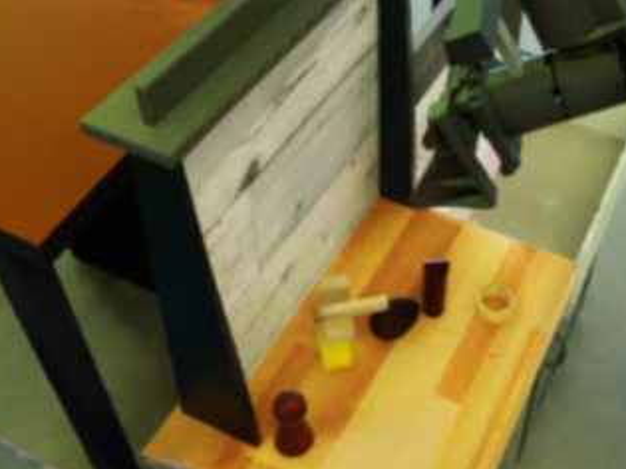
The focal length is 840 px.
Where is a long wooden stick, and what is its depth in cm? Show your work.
Position in the image: (374, 301)
Edges: (312, 316), (387, 302)
Size in pixels = √((387 - 312)² + (316 - 302)²) = 76 px
Real size ≈ 7.1 cm
Distance = focal length · real size / size in pixels = 840 · 7.1 / 76 = 78.5 cm
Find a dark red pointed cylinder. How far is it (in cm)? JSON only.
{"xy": [436, 289], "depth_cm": 84.8}
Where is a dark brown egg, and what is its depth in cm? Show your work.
Position in the image: (402, 307)
Edges: (373, 335), (417, 302)
Size in pixels = √((417 - 373)² + (335 - 302)²) = 55 px
Real size ≈ 5.6 cm
Distance = focal length · real size / size in pixels = 840 · 5.6 / 55 = 85.5 cm
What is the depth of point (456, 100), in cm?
62.9
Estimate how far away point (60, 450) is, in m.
1.327
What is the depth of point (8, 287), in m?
0.855
